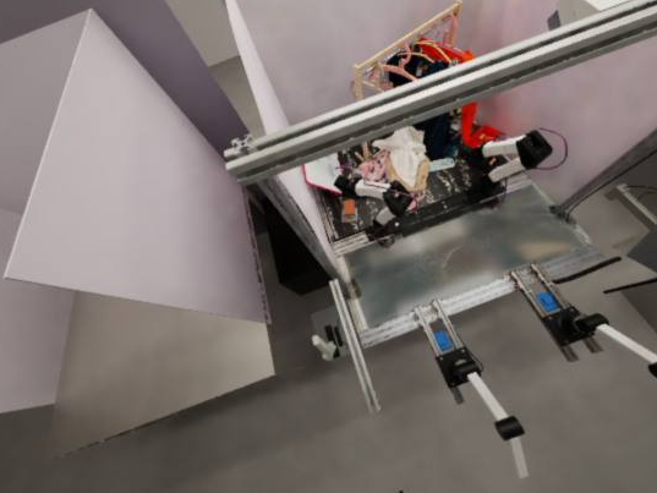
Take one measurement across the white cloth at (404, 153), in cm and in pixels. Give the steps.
True span ≈ 26.1 cm
Edges: (392, 164), (423, 138)
Span in the image = √((423 − 392)² + (164 − 138)²) = 40 px
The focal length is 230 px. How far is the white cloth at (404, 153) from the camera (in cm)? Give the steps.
Depth = focal length × true span / span in the image = 230 × 26.1 / 40 = 150.1 cm
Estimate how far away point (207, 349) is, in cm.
122.4
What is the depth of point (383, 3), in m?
1.078
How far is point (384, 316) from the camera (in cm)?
115.4
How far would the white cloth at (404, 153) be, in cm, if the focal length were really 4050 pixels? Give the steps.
Depth = focal length × true span / span in the image = 4050 × 26.1 / 40 = 2642.6 cm
